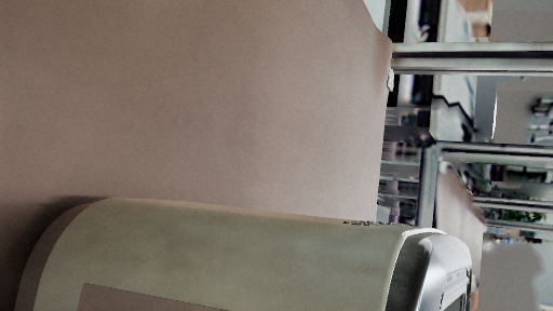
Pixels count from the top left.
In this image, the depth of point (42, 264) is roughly 241 mm.
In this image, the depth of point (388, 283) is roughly 189 mm.
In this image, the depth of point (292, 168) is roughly 553 mm.
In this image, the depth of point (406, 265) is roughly 195 mm.
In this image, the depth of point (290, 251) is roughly 209 mm.
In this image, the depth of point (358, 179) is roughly 780 mm.
